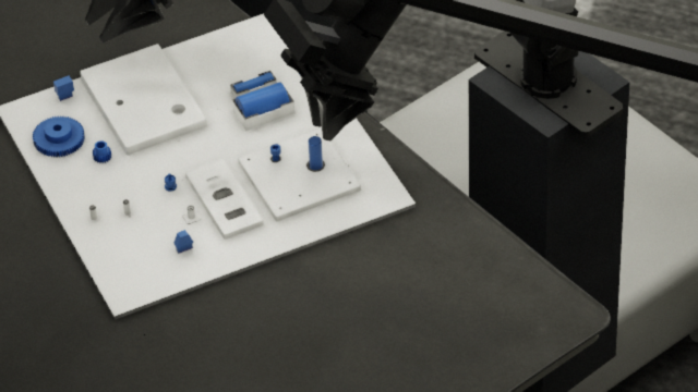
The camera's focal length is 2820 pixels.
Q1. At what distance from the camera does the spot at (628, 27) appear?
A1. Close to 15.1 ft.

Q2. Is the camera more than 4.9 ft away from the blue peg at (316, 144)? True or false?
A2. True

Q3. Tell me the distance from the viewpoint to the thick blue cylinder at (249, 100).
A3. Around 11.2 ft.

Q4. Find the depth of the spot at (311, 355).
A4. Roughly 10.4 ft.

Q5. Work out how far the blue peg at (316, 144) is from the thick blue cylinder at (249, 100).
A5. Just about 0.4 ft.

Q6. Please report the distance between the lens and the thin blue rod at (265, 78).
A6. 11.3 ft or so.

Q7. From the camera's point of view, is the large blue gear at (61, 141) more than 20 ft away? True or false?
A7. False

